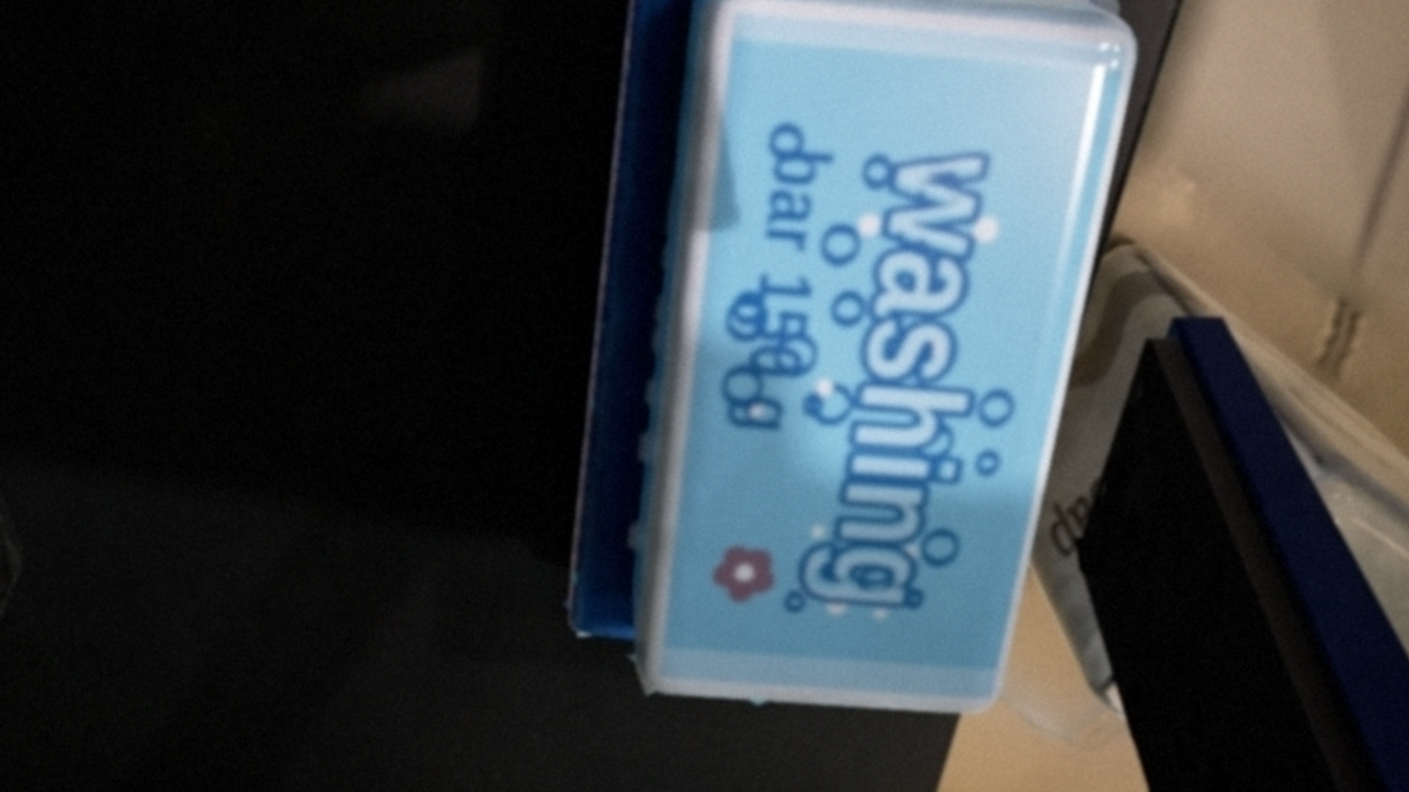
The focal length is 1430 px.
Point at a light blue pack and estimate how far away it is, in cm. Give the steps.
Location: (898, 292)
Edges: (661, 296), (1075, 339)
Span in pixels = sqrt((1075 - 661)**2 + (339 - 296)**2) = 416 px
Actual span ~ 5.1 cm
Distance = focal length * actual span / span in pixels = 1430 * 5.1 / 416 = 17.5 cm
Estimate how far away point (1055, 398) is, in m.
0.179
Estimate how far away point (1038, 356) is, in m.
0.176
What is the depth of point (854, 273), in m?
0.172
